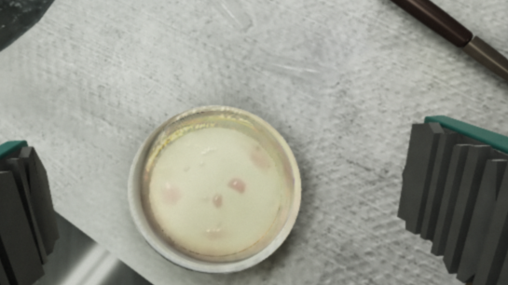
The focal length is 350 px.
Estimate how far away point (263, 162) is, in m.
0.138
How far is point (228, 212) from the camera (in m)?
0.133
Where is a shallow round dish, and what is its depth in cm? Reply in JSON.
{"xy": [219, 221], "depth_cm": 13.2}
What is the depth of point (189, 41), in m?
0.159
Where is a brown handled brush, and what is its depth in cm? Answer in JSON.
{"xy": [432, 16], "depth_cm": 15.0}
